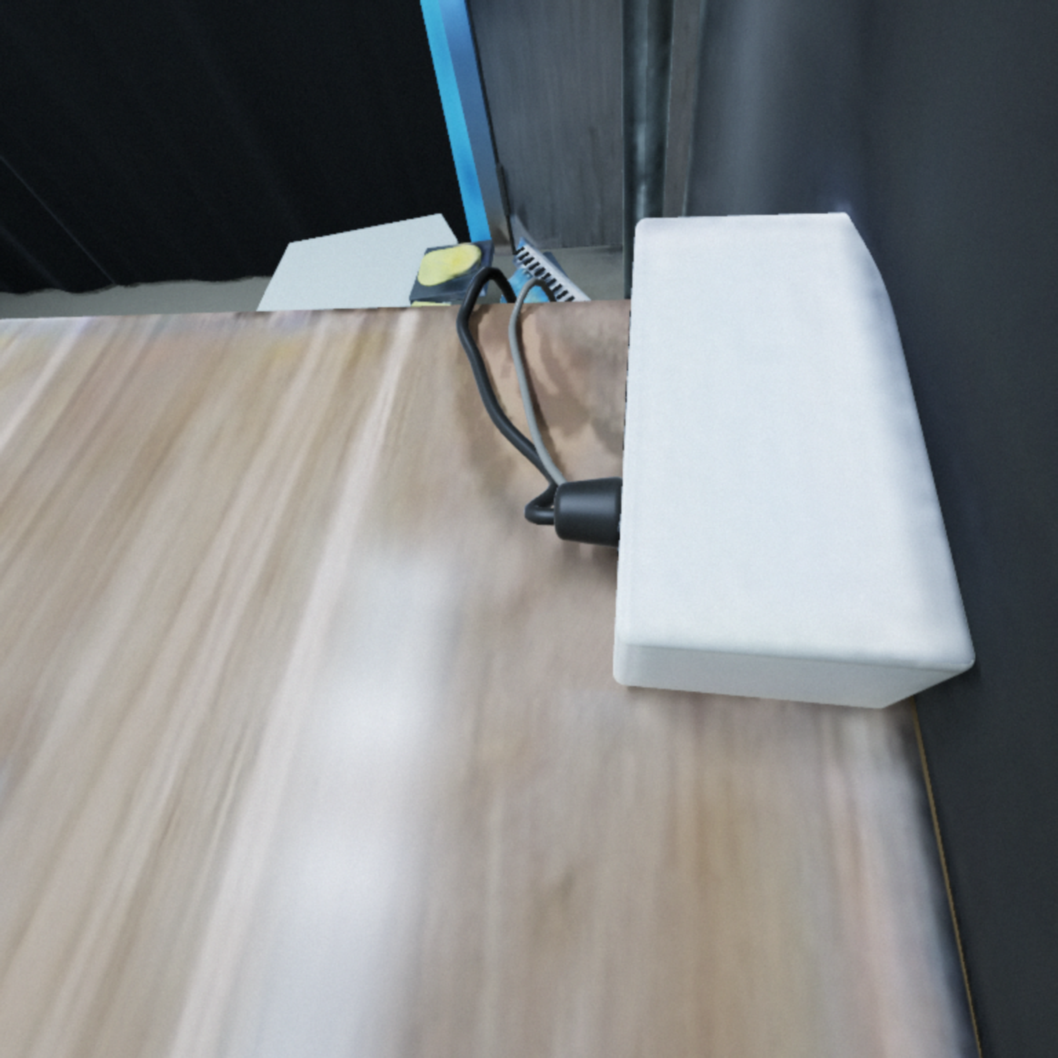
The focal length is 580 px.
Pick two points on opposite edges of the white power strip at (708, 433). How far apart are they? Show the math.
Actual size ≈ 14.6 cm
Endpoints: (644, 219), (789, 701)
Apparent size = √((789 − 644)² + (701 − 219)²) = 503 px
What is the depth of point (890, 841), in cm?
13.9
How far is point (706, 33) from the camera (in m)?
0.277
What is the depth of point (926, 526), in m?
0.126
